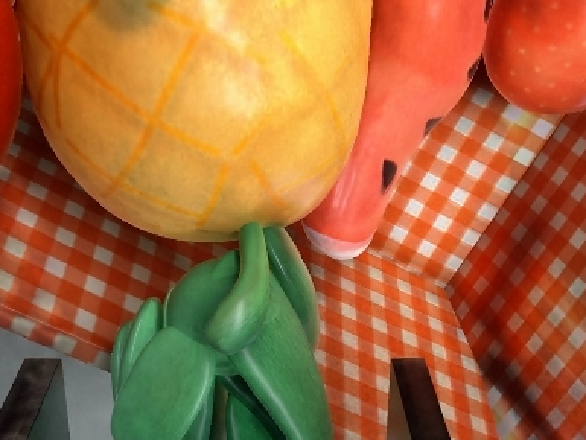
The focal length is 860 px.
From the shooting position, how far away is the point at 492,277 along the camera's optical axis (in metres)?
0.276

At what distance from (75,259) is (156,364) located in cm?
5.3

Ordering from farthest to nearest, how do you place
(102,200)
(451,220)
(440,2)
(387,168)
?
(451,220), (387,168), (440,2), (102,200)

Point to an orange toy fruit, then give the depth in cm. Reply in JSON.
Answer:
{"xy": [189, 44], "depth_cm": 15.4}

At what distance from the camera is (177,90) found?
0.157 metres

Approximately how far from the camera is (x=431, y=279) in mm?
292

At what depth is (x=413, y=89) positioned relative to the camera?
0.220 metres

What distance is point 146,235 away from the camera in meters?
0.240

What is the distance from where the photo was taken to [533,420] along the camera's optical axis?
9.75 inches

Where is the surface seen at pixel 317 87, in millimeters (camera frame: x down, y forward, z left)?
(-26, 166, -5)

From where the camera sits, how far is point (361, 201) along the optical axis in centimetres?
23.4

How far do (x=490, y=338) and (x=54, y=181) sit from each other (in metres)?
0.140

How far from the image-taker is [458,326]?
281 millimetres

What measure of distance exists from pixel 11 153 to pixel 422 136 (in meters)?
0.115

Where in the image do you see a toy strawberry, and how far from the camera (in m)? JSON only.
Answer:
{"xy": [560, 6], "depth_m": 0.217}

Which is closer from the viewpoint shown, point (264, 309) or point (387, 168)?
point (264, 309)

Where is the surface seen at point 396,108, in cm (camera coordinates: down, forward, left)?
(-2.9, 22.3, -2.7)

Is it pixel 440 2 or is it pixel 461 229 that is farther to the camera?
pixel 461 229

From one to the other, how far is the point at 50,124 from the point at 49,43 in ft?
0.059
